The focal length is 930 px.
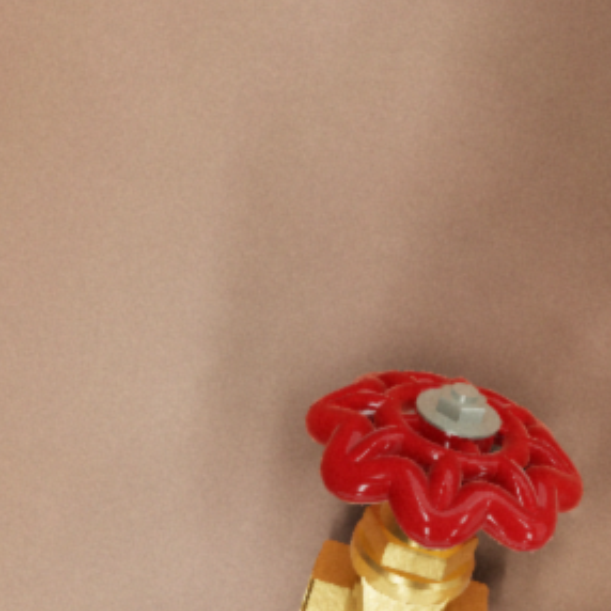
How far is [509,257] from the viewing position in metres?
0.199

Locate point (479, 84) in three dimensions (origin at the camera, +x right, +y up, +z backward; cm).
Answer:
(3.7, 4.7, -19.8)

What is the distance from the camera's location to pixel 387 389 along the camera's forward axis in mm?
186

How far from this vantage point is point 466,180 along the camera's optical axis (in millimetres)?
200

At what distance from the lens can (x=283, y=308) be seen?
208mm

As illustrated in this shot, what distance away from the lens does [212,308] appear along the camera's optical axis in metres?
0.210

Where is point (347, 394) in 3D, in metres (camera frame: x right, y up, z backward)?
(0.008, -0.017, -0.180)

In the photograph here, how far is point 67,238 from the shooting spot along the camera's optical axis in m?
0.214

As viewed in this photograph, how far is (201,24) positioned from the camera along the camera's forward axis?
20.6 cm

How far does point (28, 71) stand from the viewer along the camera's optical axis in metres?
0.212

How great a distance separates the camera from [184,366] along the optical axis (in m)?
0.212
